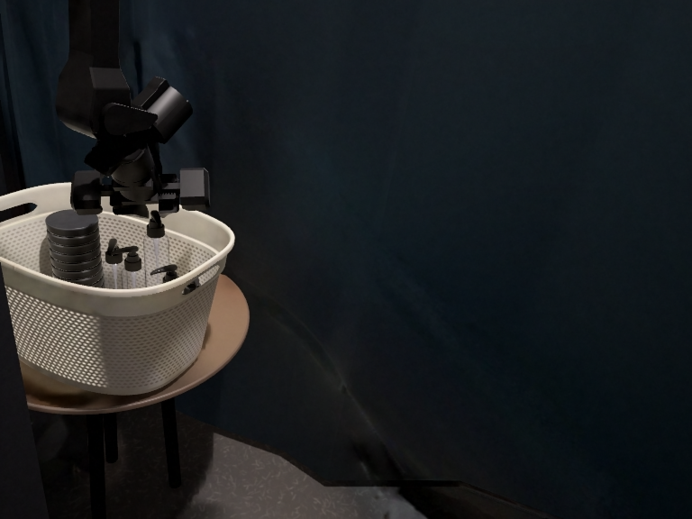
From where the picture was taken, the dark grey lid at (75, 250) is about 32 in away.
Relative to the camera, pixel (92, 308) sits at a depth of 25 in.
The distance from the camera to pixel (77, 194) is 27 in.
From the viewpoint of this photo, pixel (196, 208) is 29 in away.
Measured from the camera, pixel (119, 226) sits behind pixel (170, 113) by 10 in.
